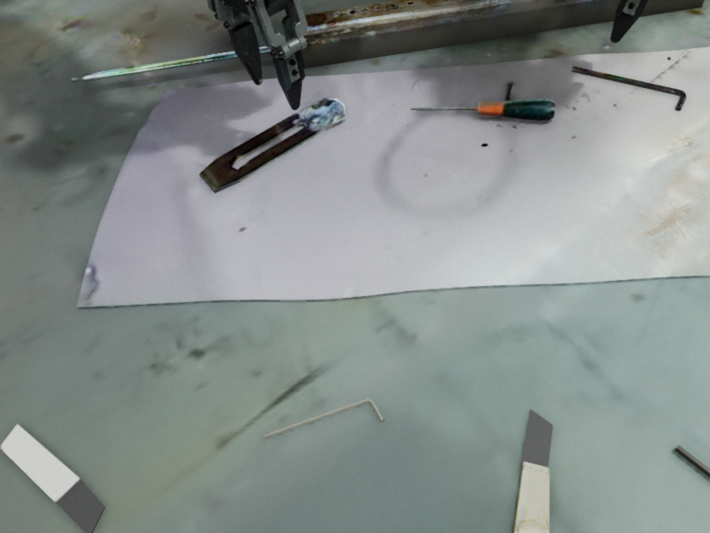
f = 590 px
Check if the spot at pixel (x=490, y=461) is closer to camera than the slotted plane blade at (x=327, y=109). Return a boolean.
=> true
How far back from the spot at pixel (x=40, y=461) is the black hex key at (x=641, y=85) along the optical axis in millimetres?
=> 172 millimeters
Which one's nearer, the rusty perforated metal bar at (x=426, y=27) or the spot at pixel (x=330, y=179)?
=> the spot at pixel (x=330, y=179)
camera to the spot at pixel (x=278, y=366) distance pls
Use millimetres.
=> 425 millimeters
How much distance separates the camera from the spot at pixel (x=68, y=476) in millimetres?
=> 387 millimeters
